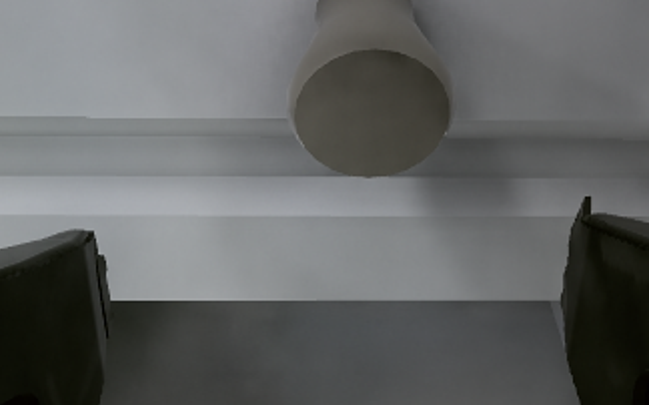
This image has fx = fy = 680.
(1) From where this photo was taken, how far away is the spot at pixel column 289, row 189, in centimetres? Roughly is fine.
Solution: ~11cm
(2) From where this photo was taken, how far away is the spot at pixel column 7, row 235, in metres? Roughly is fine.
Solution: ~0.11m
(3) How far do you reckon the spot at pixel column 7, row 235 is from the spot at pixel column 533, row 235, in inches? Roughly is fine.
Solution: ~3in
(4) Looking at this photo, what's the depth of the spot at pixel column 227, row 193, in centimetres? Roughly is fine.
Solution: ~11cm
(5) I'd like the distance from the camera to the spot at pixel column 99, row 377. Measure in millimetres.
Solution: ~72mm
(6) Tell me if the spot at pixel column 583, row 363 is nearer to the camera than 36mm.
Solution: No
